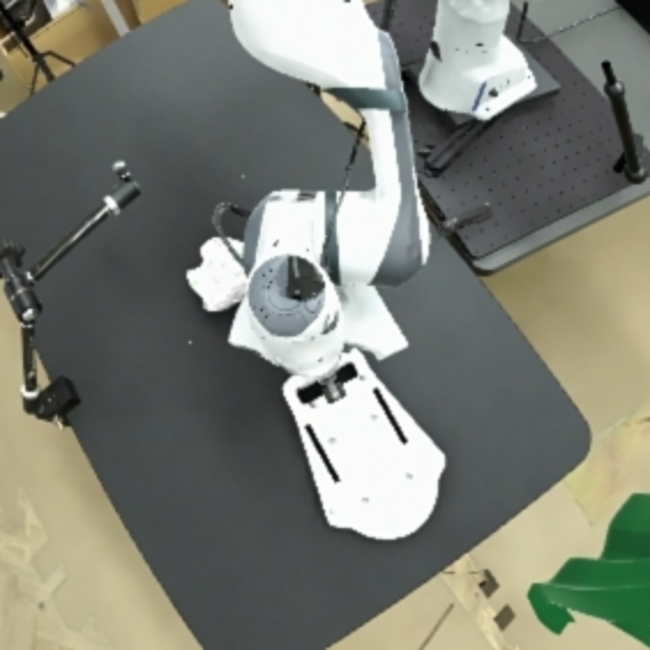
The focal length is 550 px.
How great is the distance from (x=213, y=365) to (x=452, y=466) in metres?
0.401

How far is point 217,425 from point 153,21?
0.971 meters

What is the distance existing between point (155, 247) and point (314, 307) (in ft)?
1.835

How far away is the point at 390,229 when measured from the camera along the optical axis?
0.505 meters

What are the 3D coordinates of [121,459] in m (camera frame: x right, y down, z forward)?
(-0.329, 0.207, 0.811)

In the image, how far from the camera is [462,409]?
795 mm

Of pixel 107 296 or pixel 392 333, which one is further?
pixel 107 296

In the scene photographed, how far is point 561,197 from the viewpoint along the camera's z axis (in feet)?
2.945

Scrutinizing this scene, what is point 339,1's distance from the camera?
38.6 centimetres

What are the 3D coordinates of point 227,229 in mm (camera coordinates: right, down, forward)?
(-169, -166, 924)

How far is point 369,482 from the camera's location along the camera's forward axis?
2.447ft

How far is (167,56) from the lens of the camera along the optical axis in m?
1.085

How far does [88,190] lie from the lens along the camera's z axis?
983 millimetres

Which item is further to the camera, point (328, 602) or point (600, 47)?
point (600, 47)

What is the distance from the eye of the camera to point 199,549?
2.487 ft

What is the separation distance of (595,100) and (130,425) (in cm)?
107.5

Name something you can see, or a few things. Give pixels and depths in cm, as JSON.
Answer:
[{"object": "white board", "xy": [404, 496], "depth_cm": 73.8}]

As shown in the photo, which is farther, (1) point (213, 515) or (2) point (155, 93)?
(2) point (155, 93)
